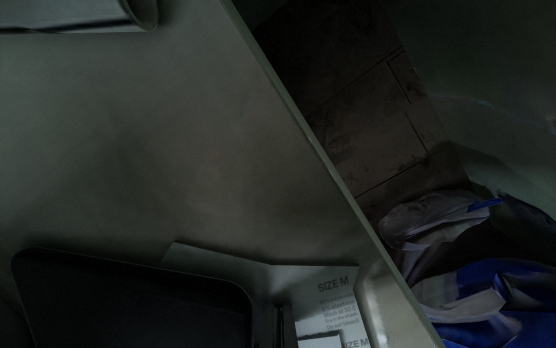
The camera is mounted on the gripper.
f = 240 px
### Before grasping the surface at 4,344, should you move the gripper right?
No

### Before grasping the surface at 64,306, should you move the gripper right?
No

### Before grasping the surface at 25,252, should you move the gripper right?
No

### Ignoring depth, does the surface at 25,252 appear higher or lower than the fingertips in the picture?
Higher

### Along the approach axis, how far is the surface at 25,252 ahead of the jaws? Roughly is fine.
2 centimetres

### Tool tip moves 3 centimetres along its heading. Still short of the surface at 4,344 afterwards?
No

